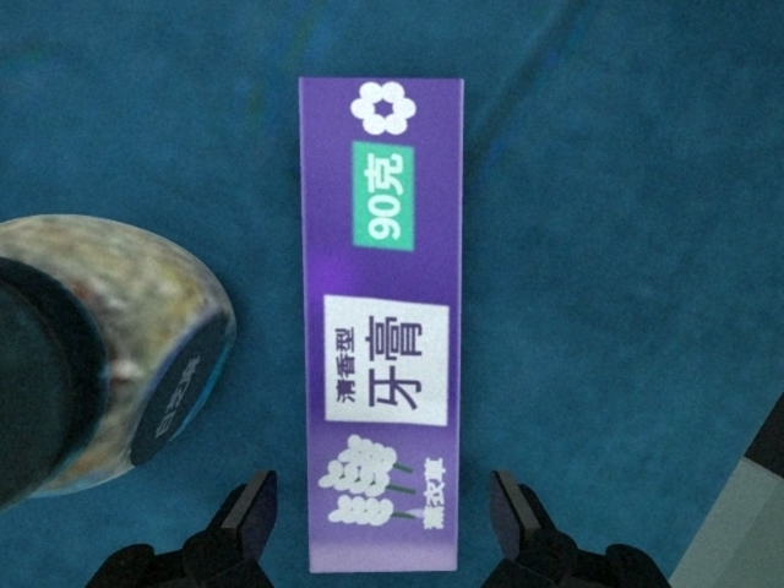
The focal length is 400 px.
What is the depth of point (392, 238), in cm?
14.7
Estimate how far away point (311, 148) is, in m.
0.144
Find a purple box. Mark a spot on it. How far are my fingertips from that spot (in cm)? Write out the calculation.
Where the fingertips would meet: pixel (383, 483), depth: about 16.8 cm
Purple box: pixel (366, 183), depth: about 14.5 cm
Forward = object depth - fingertip depth = 14.5 - 16.8 = -2.3 cm
Right of the fingertips: about -0.6 cm
Down from the fingertips: about -11.9 cm
Straight-line distance = sqrt(forward^2 + right^2 + down^2) = sqrt((-2.3)^2 + (-0.6)^2 + (-11.9)^2) = 12.1 cm
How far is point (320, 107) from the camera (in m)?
0.143
